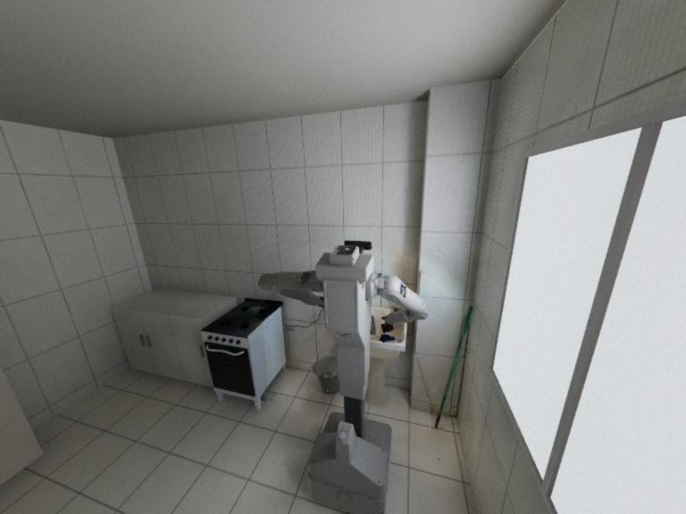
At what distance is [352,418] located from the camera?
1.62m

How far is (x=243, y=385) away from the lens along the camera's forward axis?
2200 mm

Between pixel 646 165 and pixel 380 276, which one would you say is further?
pixel 380 276

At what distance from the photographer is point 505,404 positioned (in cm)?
112.8

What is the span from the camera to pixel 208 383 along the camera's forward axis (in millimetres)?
2506

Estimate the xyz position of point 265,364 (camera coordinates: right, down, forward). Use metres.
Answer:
(-0.751, 1.046, 2.325)

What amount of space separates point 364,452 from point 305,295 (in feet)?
3.44

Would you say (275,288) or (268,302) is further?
(268,302)

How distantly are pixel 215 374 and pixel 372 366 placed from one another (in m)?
1.49

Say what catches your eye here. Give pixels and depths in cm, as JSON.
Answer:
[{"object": "white stove", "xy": [261, 339], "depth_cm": 222.9}]

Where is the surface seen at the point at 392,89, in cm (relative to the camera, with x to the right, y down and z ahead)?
(32.0, -108.2, 154.5)

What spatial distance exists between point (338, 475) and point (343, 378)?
1.791 ft

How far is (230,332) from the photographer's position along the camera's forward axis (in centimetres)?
212.2

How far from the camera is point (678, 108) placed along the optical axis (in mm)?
445

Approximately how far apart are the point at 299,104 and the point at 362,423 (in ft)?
7.58

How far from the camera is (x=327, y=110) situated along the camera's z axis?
6.248 ft

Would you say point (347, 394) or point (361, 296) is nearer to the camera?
point (361, 296)

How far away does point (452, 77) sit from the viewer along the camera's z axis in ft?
4.57
